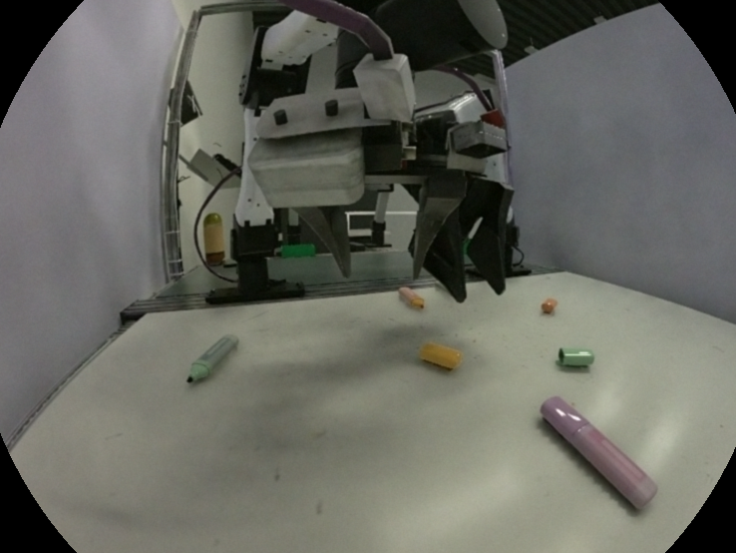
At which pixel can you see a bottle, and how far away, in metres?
(209, 234), 0.816 metres

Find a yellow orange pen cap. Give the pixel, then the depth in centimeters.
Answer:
[439,352], 26.2 centimeters

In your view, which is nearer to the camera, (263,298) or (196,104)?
(263,298)

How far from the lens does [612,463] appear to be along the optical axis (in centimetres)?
9.4

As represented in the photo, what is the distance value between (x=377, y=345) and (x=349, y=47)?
0.30 meters

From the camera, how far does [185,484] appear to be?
0.11 m

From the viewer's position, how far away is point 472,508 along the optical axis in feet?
0.35

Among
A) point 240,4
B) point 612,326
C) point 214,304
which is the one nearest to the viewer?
point 612,326

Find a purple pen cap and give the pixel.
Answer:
(555, 408)

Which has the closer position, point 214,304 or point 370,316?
point 370,316

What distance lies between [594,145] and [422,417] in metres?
0.90

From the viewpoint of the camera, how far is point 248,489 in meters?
0.12

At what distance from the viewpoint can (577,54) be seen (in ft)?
1.64

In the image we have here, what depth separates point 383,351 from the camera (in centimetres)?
30.6

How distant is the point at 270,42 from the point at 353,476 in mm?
462

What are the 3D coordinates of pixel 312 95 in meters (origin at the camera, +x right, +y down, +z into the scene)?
(-0.023, -0.076, 0.097)

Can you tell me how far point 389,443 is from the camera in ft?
0.55

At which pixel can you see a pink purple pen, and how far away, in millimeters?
(597, 443), 113 millimeters

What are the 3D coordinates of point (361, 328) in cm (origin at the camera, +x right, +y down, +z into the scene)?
(-0.9, 7.1, 37.1)

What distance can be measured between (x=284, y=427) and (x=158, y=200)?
748 mm

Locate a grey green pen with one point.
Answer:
(212, 357)

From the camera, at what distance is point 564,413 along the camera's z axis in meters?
0.15

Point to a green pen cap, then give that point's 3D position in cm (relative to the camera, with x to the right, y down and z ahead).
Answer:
(571, 356), at (21.5, 8.4, 22.8)
